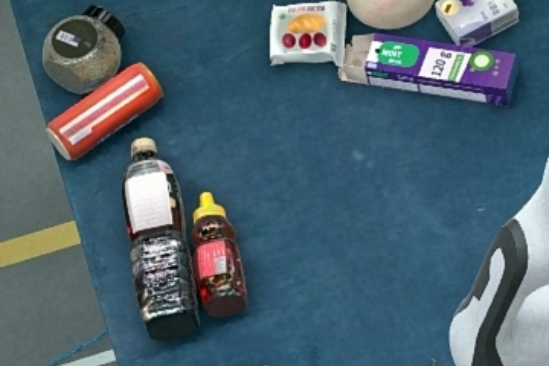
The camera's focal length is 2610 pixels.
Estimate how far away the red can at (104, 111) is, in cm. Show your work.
Physical size ≈ 15.0 cm
Opposite edges: (55, 146), (153, 77)
Size in the image = √((153 - 55)² + (146 - 77)²) = 120 px
Distance = focal length × physical size / size in the image = 2610 × 15.0 / 120 = 326.2 cm
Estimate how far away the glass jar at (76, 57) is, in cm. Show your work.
Physical size ≈ 10.0 cm
Opposite edges: (54, 80), (108, 26)
Size in the image = √((108 - 54)² + (80 - 26)²) = 76 px
Distance = focal length × physical size / size in the image = 2610 × 10.0 / 76 = 343.4 cm
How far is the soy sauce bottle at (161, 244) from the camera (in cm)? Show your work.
Physical size ≈ 6.4 cm
Opposite edges: (132, 249), (185, 241)
Size in the image = √((185 - 132)² + (249 - 241)²) = 54 px
Distance = focal length × physical size / size in the image = 2610 × 6.4 / 54 = 309.3 cm
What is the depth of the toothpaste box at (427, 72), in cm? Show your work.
Physical size ≈ 6.5 cm
Opposite edges: (425, 92), (432, 41)
Size in the image = √((432 - 425)² + (92 - 41)²) = 51 px
Distance = focal length × physical size / size in the image = 2610 × 6.5 / 51 = 332.6 cm
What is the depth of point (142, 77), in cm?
327.5
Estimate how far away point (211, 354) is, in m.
3.131
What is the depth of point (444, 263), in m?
3.166
